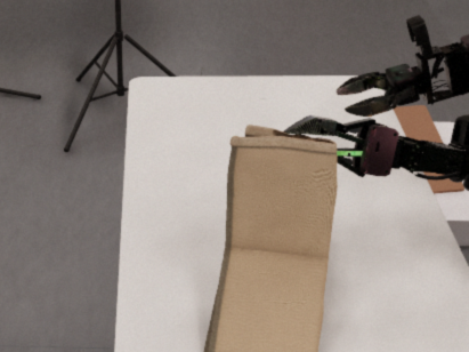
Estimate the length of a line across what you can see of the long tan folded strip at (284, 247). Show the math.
True size ≈ 16.3 cm
Opposite edges: (226, 240), (328, 253)
Size in pixels = √((328 − 226)² + (253 − 240)²) = 103 px
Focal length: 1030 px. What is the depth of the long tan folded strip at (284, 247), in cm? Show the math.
Distance = focal length × true size ÷ size in pixels = 1030 × 16.3 ÷ 103 = 163.0 cm
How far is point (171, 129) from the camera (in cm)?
225.8
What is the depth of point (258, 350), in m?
1.547
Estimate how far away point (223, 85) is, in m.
2.464
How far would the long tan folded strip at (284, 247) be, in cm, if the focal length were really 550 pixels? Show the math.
Distance = focal length × true size ÷ size in pixels = 550 × 16.3 ÷ 103 = 87.0 cm
